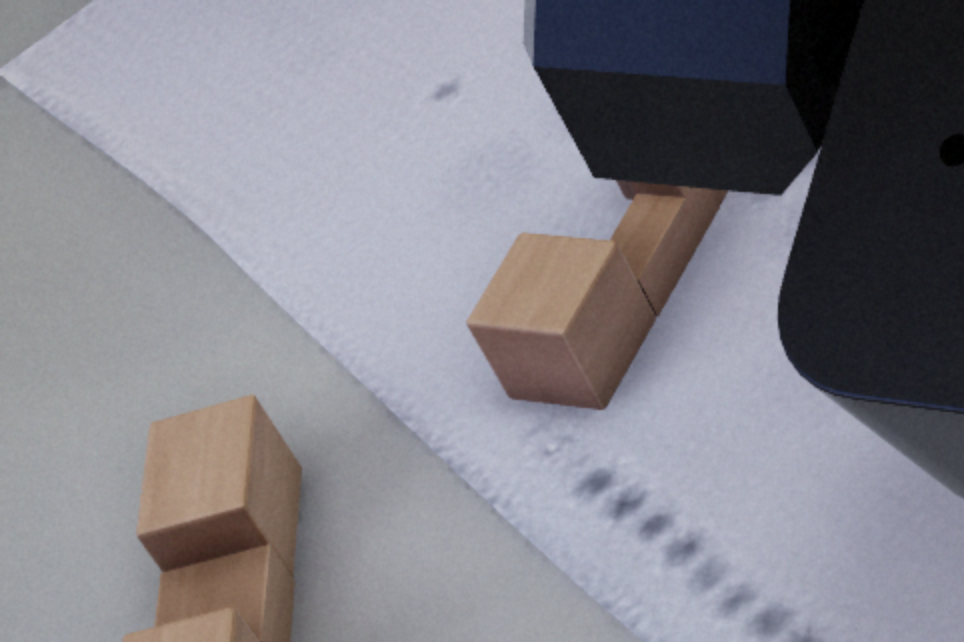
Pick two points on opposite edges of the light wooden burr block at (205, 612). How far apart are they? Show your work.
True size ≈ 2.0 cm
Opposite edges: (156, 607), (291, 621)
Size in the image = √((291 − 156)² + (621 − 607)²) = 136 px
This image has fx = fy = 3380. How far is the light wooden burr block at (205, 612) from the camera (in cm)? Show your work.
Depth = focal length × true size / size in the image = 3380 × 2.0 / 136 = 49.7 cm
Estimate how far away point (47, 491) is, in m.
0.549
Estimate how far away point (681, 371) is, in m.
0.510
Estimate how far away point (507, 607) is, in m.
0.494
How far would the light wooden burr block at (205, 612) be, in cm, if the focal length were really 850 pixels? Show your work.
Depth = focal length × true size / size in the image = 850 × 2.0 / 136 = 12.5 cm
